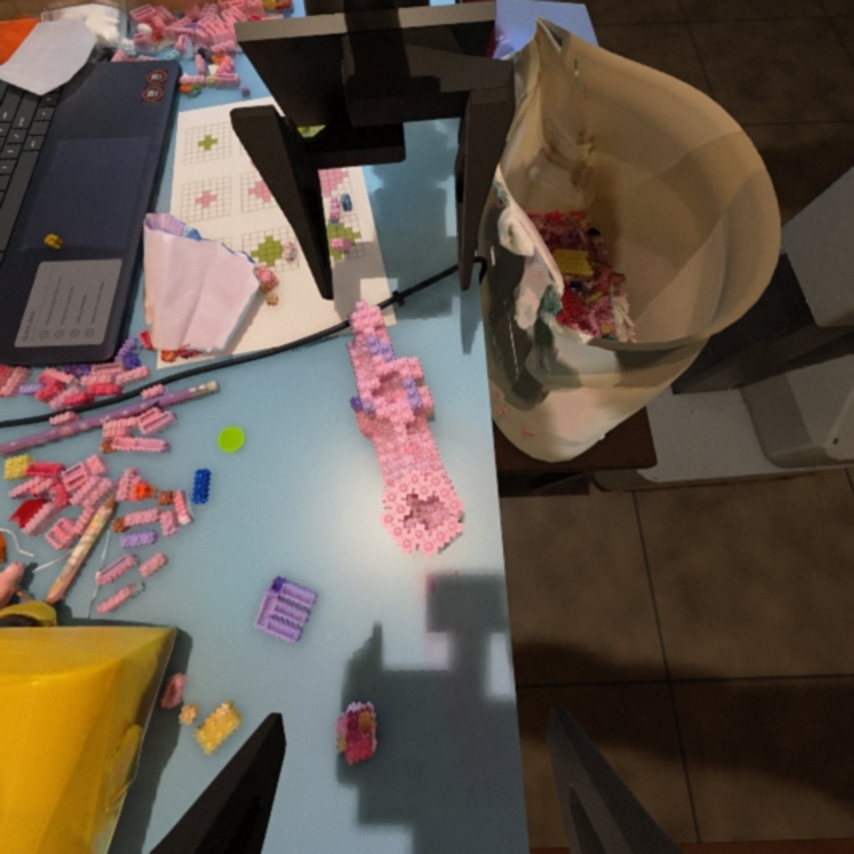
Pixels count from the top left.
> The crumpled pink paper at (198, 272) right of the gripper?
nope
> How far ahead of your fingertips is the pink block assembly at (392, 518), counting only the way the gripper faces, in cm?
Roughly 8.1 centimeters ahead of the tips.
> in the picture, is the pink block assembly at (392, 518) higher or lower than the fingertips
In the picture, the pink block assembly at (392, 518) appears higher than the fingertips.
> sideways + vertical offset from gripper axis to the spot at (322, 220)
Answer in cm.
To line the gripper up with the spot at (322, 220) in its own frame, it should move 5.5 centimeters to the left and 16.2 centimeters up.
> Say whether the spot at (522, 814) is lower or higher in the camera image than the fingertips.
In the camera image, the spot at (522, 814) appears lower than the fingertips.
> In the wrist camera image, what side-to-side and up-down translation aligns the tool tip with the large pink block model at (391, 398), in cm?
Shift it 2.0 centimeters to the left and 6.1 centimeters up.
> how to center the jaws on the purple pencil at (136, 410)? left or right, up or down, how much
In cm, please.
Approximately 20.9 centimeters to the left and 4.6 centimeters up.
